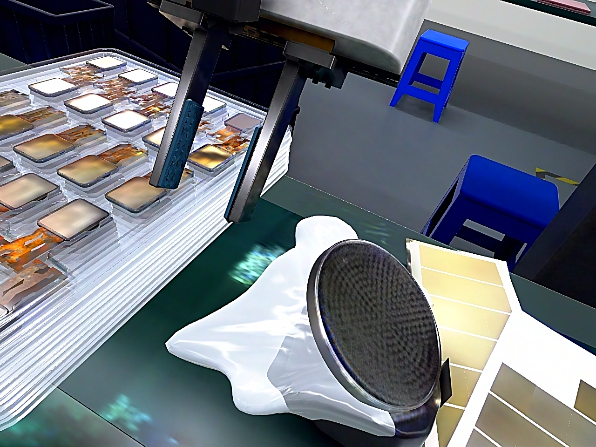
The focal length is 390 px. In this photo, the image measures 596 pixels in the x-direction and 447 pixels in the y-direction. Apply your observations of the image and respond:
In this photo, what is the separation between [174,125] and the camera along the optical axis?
0.22m

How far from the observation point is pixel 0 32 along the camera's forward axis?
114.6 centimetres

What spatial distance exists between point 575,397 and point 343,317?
222 mm

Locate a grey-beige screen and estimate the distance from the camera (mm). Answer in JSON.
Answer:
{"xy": [66, 220], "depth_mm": 283}

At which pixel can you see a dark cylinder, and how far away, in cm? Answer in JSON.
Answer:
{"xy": [355, 373], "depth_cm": 21.8}

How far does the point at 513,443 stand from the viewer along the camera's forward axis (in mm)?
275

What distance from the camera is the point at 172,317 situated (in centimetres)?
30.9

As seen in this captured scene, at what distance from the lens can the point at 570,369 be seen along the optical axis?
332 mm

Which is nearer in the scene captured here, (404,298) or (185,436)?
(185,436)

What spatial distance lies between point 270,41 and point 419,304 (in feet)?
0.67

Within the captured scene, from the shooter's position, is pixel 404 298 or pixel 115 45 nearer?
pixel 404 298

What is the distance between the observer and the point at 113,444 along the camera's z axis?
0.777 feet

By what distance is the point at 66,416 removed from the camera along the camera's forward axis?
0.24 meters

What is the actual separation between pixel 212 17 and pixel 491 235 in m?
1.81

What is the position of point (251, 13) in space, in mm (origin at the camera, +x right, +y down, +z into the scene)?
(-21, -95, 179)

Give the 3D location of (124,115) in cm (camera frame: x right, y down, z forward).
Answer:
(-18.0, -11.2, 41.0)

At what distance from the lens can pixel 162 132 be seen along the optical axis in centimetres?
39.8

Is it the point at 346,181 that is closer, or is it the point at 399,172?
the point at 346,181

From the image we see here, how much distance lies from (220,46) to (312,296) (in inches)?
6.12

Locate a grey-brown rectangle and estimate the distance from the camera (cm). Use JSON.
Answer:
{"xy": [512, 383], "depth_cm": 31.1}
